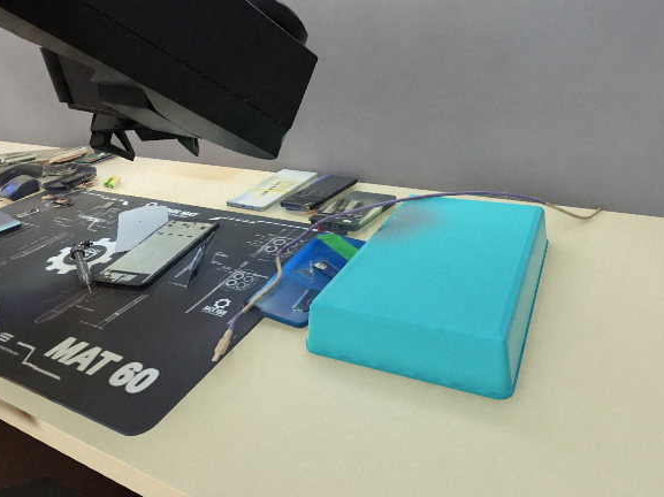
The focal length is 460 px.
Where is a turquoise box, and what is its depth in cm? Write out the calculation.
Location: (426, 277)
Endpoints: (346, 263), (533, 306)
Apparent span = √((533 − 346)² + (306 − 263)²) = 192 px
Physical span ≈ 17.6 cm
Depth = focal length × physical span ÷ apparent span = 460 × 17.6 ÷ 192 = 42.2 cm
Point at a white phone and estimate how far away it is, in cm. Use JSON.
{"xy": [276, 192], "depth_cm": 73.5}
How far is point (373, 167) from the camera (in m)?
0.751
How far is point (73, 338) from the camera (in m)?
0.445
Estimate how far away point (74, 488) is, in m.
1.120
